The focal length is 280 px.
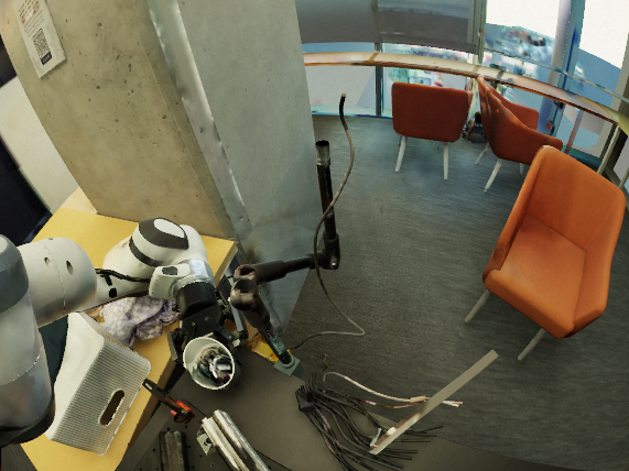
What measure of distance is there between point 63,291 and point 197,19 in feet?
1.928

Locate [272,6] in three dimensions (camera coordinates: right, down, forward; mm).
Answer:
(-129, -764, 717)

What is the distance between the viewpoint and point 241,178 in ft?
2.556

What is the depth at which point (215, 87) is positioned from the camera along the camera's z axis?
1.915 ft

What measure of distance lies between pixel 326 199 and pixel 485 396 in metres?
1.265

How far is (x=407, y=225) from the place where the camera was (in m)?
1.736

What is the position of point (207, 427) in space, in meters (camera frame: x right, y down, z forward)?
(-0.154, 0.281, 0.326)

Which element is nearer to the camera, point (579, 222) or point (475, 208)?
point (579, 222)

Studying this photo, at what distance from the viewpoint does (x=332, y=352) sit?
1249 mm

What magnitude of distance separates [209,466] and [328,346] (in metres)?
1.004

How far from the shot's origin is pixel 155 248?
1.521ft

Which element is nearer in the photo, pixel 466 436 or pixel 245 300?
pixel 245 300

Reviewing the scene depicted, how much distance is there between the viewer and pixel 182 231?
0.530 m

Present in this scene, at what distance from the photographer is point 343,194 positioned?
78.57 inches

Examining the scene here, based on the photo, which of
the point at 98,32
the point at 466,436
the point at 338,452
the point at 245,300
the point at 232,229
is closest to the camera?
the point at 245,300

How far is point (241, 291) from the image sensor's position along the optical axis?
0.259m

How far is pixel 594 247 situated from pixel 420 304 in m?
0.950
